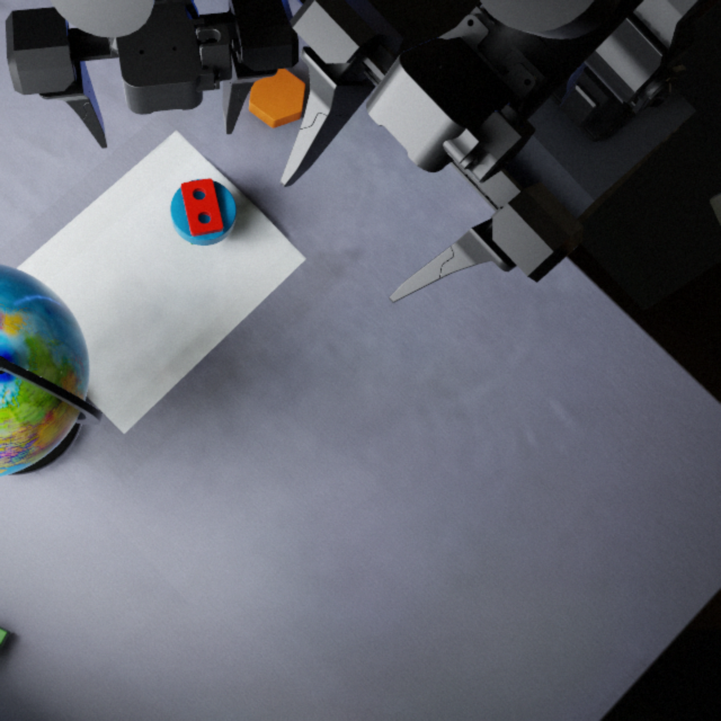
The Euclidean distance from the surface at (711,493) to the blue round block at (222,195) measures 47 centimetres.
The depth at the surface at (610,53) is 80 centimetres.
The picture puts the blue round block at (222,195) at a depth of 82 centimetres.
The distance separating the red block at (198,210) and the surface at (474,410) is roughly 28 centimetres.
